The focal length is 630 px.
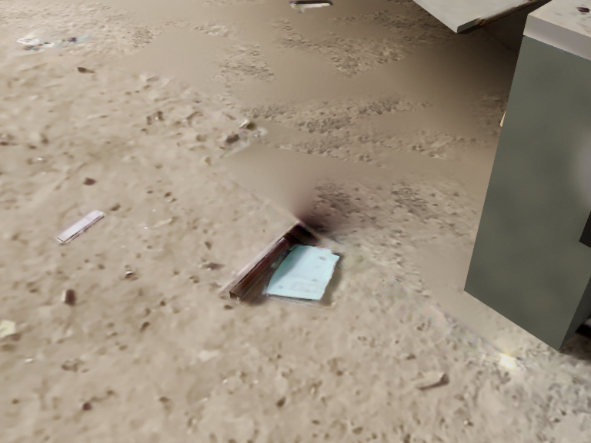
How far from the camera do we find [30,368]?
53.0 cm

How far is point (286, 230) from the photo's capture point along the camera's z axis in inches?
25.29

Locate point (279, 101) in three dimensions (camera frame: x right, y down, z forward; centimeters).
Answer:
(-2.0, -15.8, 82.4)

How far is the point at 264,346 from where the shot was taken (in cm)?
53.7

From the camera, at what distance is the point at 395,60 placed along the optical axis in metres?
0.898

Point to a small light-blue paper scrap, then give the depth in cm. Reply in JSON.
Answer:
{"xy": [302, 275], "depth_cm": 58.4}

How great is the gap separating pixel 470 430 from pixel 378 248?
0.206 metres

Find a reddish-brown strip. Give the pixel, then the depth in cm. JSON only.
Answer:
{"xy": [240, 287], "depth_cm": 57.5}

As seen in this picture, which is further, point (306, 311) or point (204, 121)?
point (204, 121)

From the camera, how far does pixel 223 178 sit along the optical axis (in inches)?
27.87

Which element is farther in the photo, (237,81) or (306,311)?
(237,81)

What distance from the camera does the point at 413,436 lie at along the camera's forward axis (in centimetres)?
47.1

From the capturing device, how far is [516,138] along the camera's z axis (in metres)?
0.446

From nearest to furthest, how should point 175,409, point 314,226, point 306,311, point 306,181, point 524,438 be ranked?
1. point 524,438
2. point 175,409
3. point 306,311
4. point 314,226
5. point 306,181

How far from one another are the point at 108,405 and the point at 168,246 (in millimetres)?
177

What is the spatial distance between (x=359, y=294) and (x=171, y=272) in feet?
0.593

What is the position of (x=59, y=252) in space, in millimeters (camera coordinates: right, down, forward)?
(-231, 31, 629)

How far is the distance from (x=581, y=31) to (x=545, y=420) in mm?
291

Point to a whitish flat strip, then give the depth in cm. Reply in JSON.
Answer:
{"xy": [89, 217], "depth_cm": 66.2}

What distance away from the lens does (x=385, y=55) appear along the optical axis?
909 millimetres
